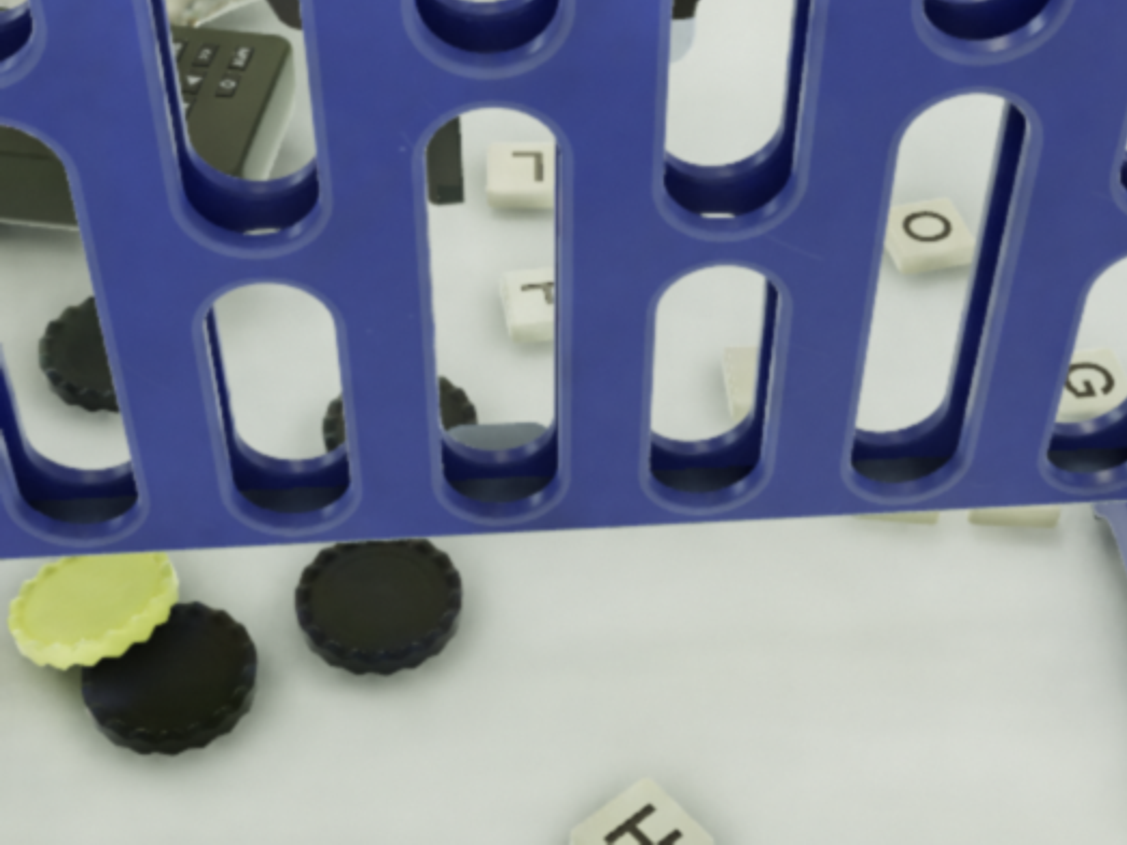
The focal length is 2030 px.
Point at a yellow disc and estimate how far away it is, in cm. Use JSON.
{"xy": [89, 604], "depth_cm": 38.7}
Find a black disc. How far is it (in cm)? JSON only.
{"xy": [419, 587], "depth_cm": 39.9}
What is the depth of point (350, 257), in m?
0.302
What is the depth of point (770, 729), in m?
0.386
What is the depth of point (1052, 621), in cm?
40.7
